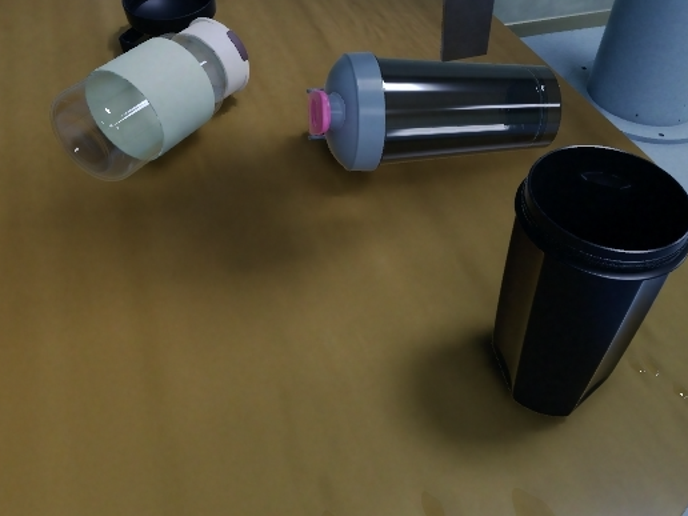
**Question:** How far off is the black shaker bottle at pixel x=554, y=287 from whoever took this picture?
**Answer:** 33.4 centimeters

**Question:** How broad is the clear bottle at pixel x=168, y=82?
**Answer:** 7.7 centimeters

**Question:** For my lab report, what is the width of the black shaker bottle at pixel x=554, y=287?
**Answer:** 8.7 centimeters

